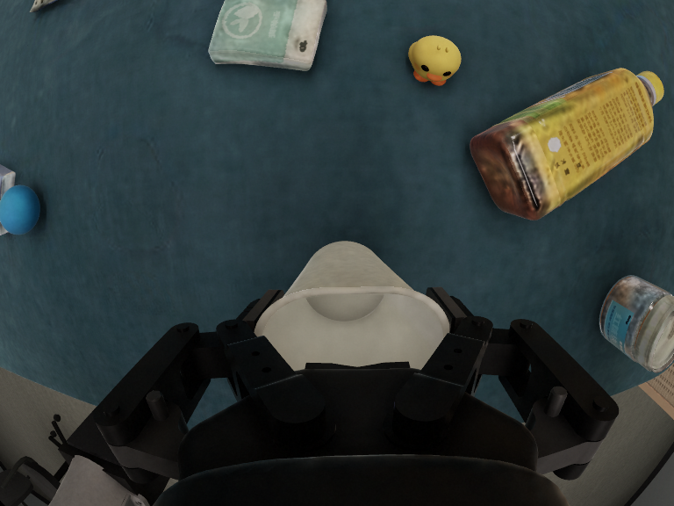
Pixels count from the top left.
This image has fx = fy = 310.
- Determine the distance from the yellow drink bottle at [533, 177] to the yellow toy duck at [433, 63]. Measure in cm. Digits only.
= 9.2
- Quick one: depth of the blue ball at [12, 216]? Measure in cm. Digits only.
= 17.7
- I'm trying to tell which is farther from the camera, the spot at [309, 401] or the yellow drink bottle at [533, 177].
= yellow drink bottle at [533, 177]
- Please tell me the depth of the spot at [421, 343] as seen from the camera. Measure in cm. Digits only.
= 13.5
